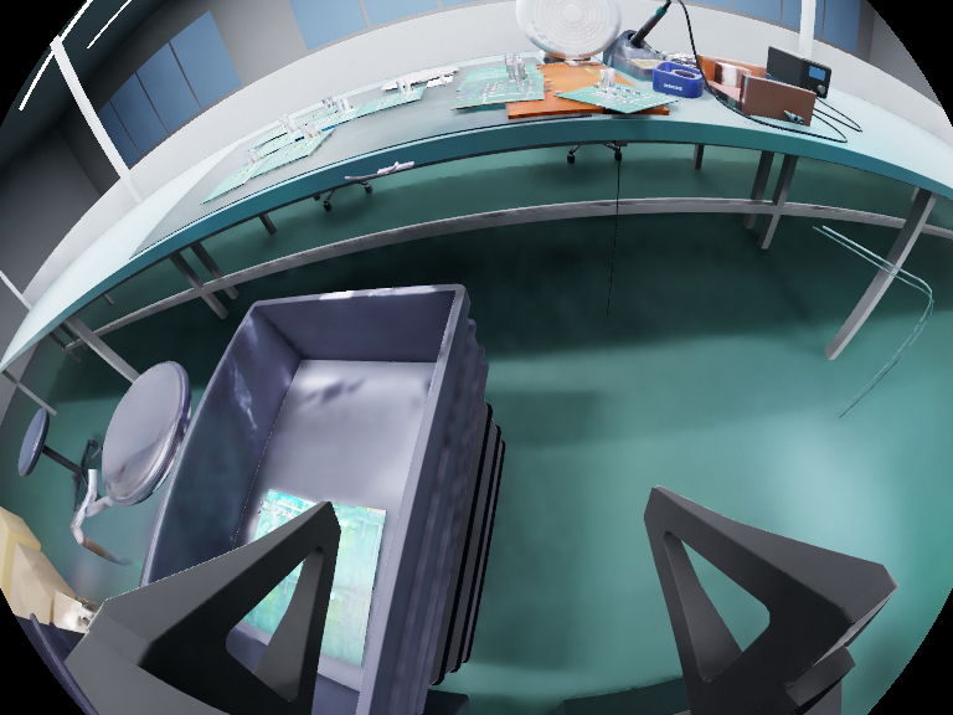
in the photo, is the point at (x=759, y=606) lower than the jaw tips yes
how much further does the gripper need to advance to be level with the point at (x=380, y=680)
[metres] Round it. 0.04 m
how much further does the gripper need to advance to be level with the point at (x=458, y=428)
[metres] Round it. 0.35 m
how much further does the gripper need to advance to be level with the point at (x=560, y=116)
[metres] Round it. 0.36 m
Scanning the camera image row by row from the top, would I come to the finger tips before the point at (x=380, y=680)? yes
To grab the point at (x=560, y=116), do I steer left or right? right
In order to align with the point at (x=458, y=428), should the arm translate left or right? left
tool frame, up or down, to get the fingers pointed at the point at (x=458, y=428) down
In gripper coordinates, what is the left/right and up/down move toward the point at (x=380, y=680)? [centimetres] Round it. 9 cm left / 28 cm down
